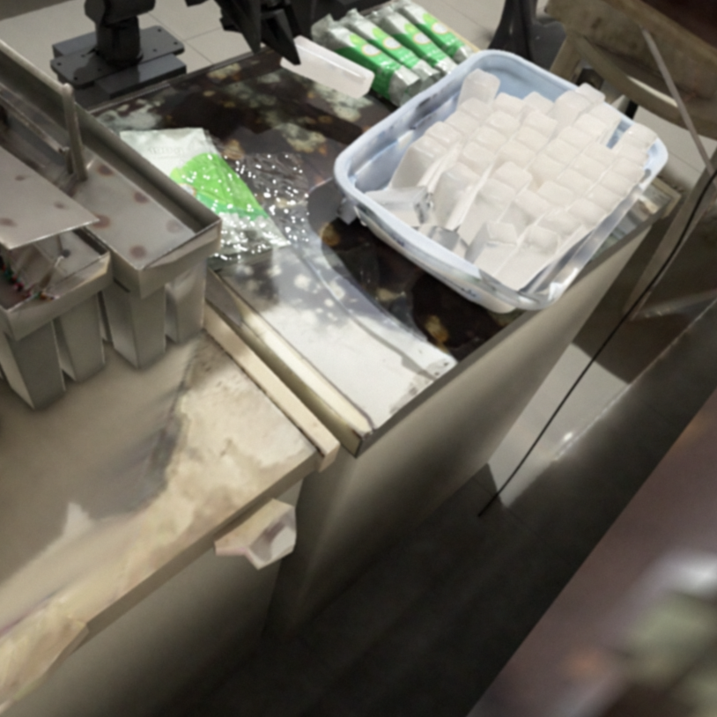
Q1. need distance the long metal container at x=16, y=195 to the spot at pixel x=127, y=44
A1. About 57.8 cm, straight-line.

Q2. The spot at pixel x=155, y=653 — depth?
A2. Somewhere near 92.5 cm.

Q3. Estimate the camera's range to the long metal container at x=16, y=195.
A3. Around 60.9 cm.

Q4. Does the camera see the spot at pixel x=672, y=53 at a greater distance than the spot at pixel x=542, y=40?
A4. No.

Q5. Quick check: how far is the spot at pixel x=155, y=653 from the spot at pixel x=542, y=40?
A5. 218.2 cm or so.

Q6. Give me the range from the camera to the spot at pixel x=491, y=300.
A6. 91.9 cm from the camera.

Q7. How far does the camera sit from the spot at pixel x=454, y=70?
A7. Its depth is about 110.6 cm.

